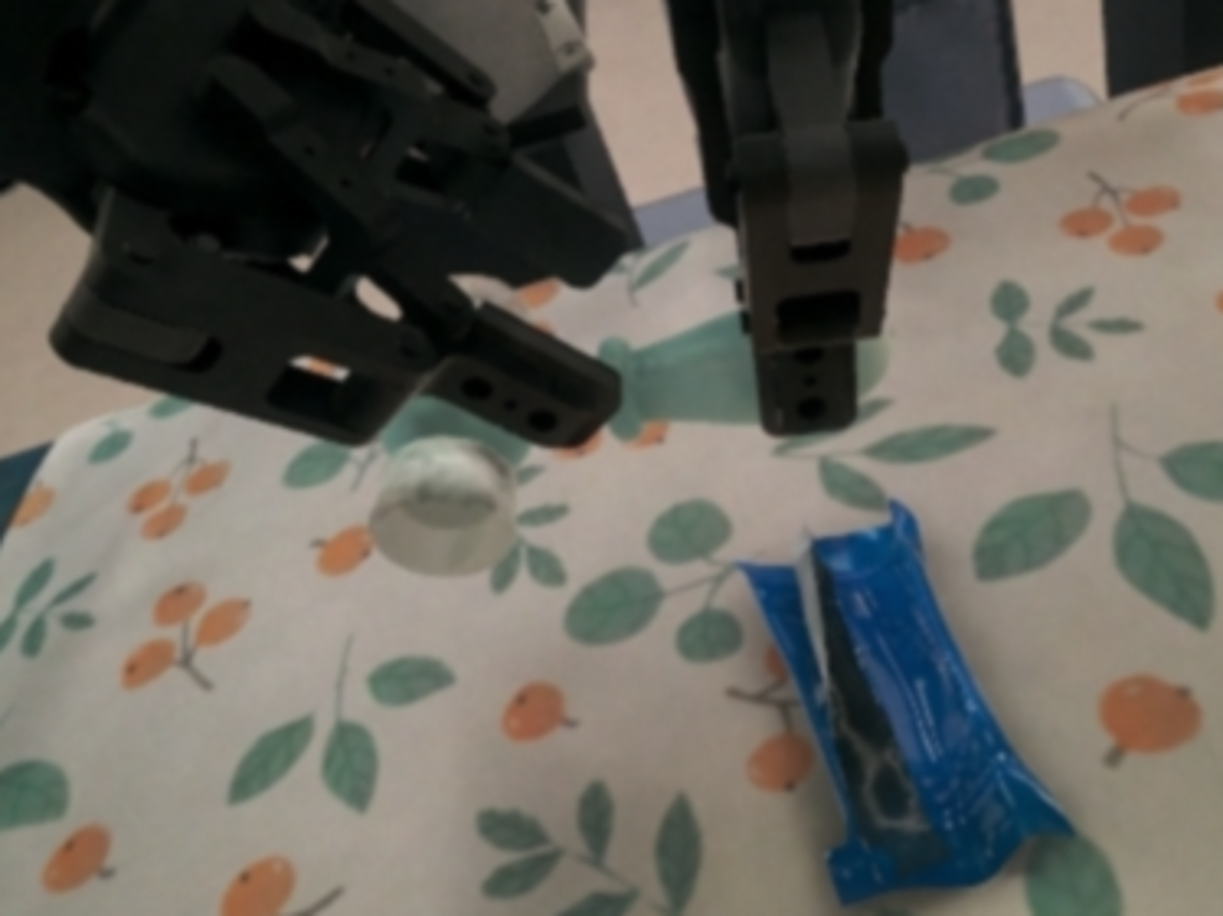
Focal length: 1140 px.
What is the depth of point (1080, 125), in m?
0.534
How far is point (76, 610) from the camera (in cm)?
47.4
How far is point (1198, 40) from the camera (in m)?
0.661
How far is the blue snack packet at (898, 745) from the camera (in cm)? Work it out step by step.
True size ≈ 11.0 cm
Edge pixels: (798, 534), (965, 886)
Size in the image = √((965 - 798)² + (886 - 534)²) = 390 px
Depth = focal length × true size / size in the image = 1140 × 11.0 / 390 = 32.2 cm
